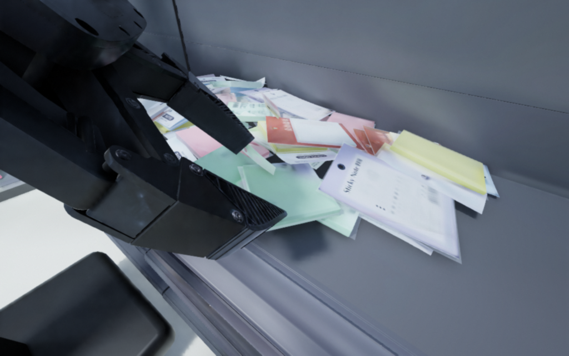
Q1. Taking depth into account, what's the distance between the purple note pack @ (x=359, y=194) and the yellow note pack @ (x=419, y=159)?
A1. 9.8cm

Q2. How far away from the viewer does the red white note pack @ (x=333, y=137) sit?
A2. 25.1cm

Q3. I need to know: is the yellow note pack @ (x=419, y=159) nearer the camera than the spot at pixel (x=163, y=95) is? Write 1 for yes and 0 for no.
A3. 0

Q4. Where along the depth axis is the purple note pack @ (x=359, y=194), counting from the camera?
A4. 18.4cm

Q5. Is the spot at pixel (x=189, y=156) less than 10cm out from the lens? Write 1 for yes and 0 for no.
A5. 0

